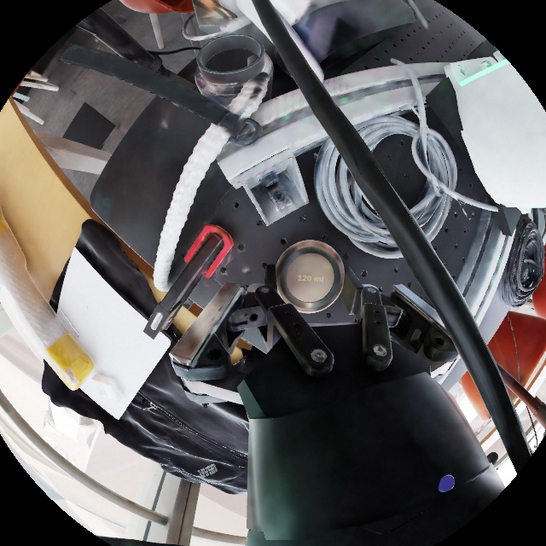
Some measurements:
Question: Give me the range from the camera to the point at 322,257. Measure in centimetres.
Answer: 15 cm

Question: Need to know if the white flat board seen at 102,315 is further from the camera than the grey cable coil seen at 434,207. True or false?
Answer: True

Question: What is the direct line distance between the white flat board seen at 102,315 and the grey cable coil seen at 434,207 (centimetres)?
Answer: 41 cm

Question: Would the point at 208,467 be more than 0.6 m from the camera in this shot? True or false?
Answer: False

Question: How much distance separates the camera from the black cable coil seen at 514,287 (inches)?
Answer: 7 in

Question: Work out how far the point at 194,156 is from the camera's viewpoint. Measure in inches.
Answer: 5 in

